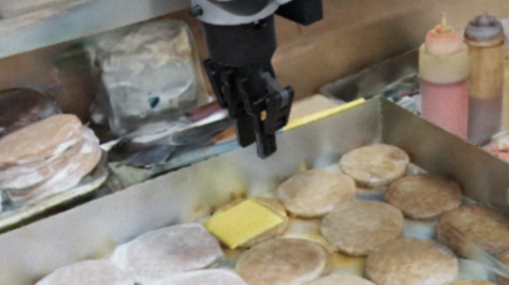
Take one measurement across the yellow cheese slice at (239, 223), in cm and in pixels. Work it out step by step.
Actual size ≈ 7.7 cm
Opposite edges: (214, 236), (268, 209)
Size in the image = √((268 − 214)² + (236 − 209)²) = 60 px
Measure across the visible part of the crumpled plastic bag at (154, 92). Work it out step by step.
Actual size ≈ 15.7 cm
Opposite edges: (135, 29), (167, 134)
Size in the image = √((167 − 135)² + (134 − 29)²) = 110 px
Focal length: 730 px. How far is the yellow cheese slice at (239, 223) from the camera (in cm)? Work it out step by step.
Depth = focal length × actual size ÷ size in the image = 730 × 7.7 ÷ 60 = 93.7 cm
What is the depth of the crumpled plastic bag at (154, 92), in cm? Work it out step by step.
Depth = focal length × actual size ÷ size in the image = 730 × 15.7 ÷ 110 = 104.2 cm
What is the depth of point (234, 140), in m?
1.00
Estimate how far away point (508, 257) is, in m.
0.80
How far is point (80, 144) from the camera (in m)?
0.81
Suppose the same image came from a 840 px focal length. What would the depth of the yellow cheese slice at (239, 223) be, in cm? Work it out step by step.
Depth = focal length × actual size ÷ size in the image = 840 × 7.7 ÷ 60 = 107.8 cm
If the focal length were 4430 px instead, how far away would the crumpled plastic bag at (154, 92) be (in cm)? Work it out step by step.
Depth = focal length × actual size ÷ size in the image = 4430 × 15.7 ÷ 110 = 632.3 cm
